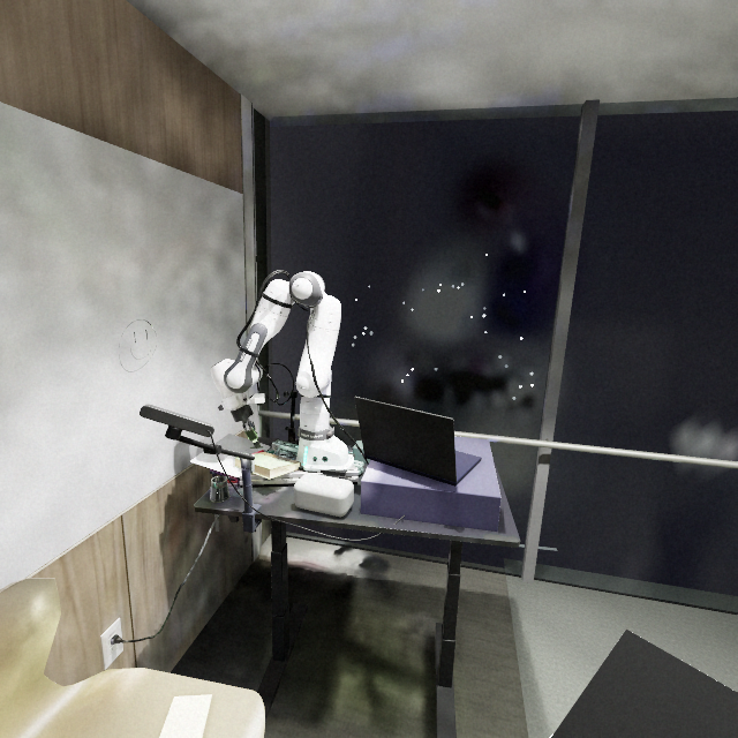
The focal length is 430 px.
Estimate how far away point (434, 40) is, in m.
1.514
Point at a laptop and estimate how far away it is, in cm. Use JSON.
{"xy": [419, 447], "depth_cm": 137.6}
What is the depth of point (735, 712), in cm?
69.5
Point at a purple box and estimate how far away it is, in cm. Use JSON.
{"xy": [464, 509], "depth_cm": 133.3}
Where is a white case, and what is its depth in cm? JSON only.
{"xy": [309, 498], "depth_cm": 138.9}
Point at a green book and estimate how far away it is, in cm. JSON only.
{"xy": [263, 464], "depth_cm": 154.0}
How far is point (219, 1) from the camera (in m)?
1.337
